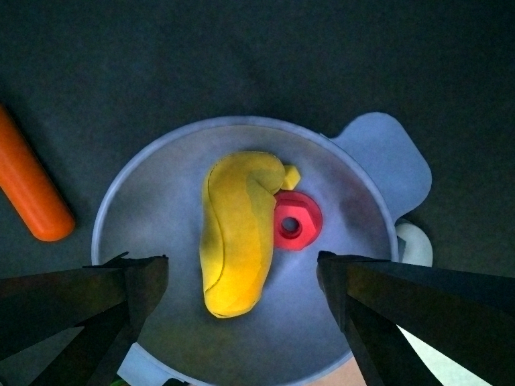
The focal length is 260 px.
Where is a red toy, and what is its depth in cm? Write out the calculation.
Pixel: (298, 204)
Opposite edges: (298, 191), (298, 250)
Size in pixels = 250 - 191 = 59 px
Actual size: about 3.1 cm
Depth = focal length * actual size / size in pixels = 260 * 3.1 / 59 = 13.7 cm
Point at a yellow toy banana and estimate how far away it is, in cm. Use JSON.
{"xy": [239, 196], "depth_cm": 10.6}
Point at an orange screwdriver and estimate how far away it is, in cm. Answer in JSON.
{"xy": [37, 210], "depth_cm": 13.4}
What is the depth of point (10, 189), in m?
0.130
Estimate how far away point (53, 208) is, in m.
0.138
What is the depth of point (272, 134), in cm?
10.9
